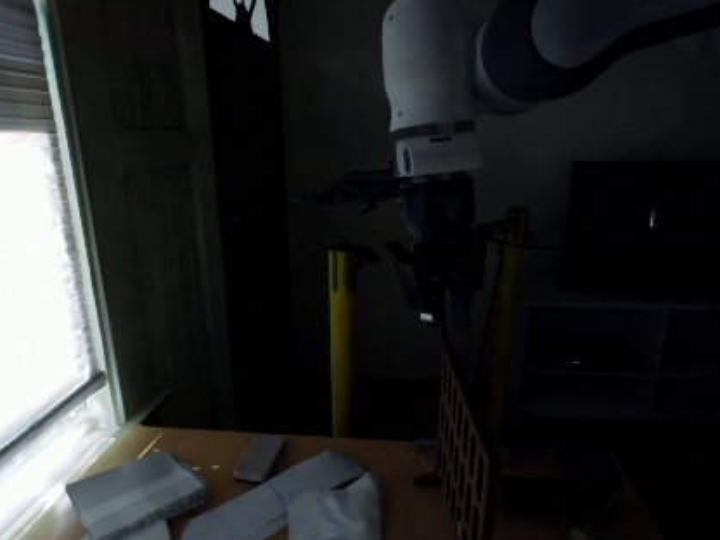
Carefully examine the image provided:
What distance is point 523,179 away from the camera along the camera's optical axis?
2.217 metres

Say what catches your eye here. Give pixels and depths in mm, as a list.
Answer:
- yellow post (341,326): 1150 mm
- crumpled paper (334,528): 662 mm

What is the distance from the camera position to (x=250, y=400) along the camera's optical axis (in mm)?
1878

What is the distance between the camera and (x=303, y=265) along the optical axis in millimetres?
2454

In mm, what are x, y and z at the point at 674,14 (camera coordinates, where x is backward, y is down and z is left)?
(-397, -208, -256)

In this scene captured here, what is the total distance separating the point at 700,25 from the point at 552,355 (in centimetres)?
179.3

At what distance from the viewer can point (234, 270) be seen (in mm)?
1665

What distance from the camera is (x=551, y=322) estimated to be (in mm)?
2286

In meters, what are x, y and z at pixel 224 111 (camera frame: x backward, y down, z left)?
(-1.547, -0.493, 0.422)

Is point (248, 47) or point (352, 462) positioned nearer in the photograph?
point (352, 462)

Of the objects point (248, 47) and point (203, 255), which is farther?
point (248, 47)

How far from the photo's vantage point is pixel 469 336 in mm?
2454

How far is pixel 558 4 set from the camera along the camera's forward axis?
372 millimetres

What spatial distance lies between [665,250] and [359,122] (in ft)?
4.618

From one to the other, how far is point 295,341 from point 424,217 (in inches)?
81.21

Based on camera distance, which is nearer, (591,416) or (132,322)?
(132,322)

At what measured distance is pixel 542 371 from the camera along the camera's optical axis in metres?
2.004

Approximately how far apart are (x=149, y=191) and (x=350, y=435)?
2.482 feet
